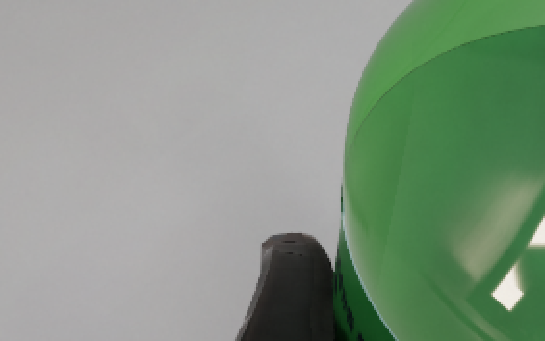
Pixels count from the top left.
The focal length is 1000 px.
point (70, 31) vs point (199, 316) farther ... point (70, 31)
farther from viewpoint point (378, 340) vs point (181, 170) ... point (181, 170)
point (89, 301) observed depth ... 292 mm
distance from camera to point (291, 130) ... 341 mm
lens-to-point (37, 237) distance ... 309 mm
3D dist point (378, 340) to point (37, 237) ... 238 mm
